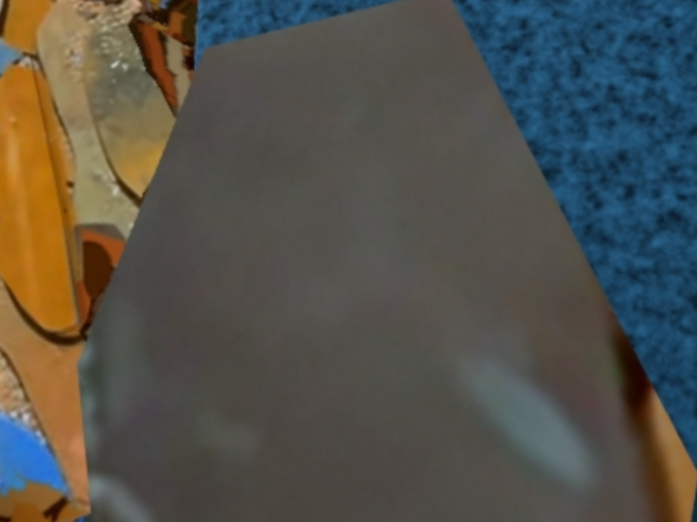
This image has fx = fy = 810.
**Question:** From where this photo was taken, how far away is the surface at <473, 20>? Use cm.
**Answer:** about 16.3 centimetres

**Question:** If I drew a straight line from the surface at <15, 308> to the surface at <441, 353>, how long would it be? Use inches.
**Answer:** about 17.5 inches

